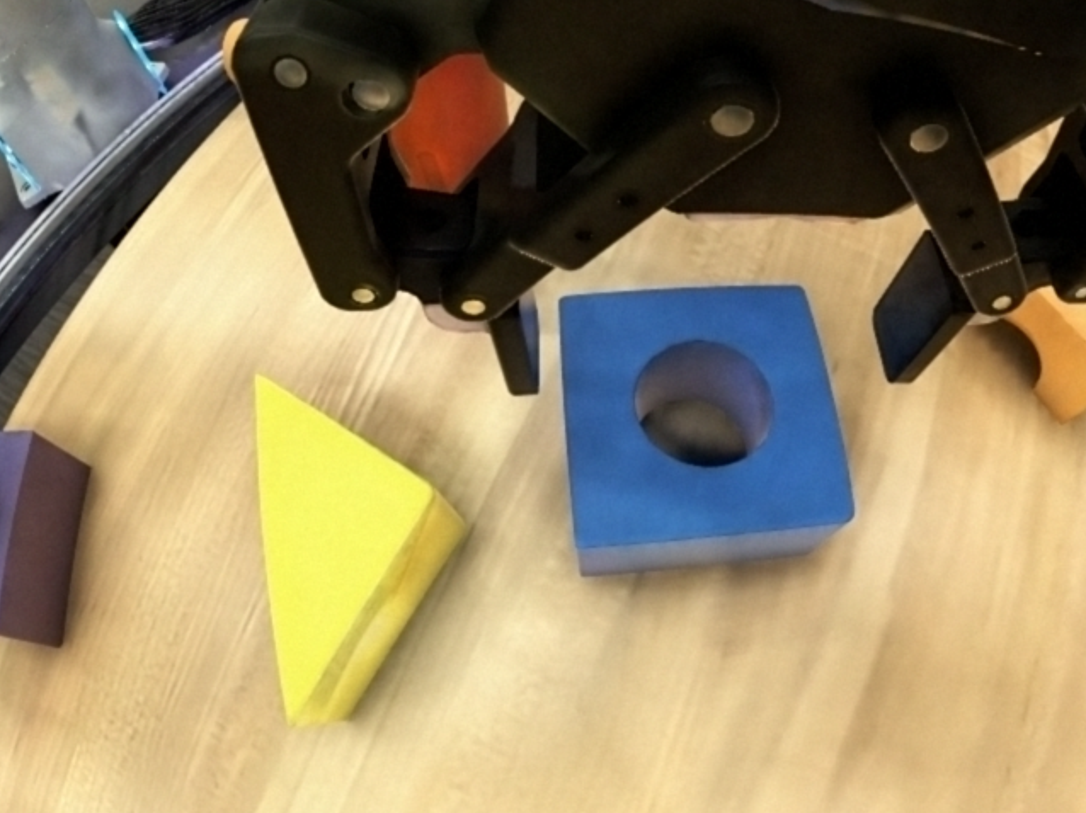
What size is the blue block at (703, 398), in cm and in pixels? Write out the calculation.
Physical size ≈ 8.1 cm
Endpoints: (694, 287), (717, 564)
Apparent size = √((717 - 694)² + (564 - 287)²) = 278 px
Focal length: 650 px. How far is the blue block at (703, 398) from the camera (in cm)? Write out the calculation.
Distance = focal length × physical size / apparent size = 650 × 8.1 / 278 = 18.9 cm
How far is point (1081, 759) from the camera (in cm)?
17.3
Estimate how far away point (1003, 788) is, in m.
0.172
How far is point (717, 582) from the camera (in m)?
0.196
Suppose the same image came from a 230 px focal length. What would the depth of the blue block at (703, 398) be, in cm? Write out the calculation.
Distance = focal length × physical size / apparent size = 230 × 8.1 / 278 = 6.7 cm
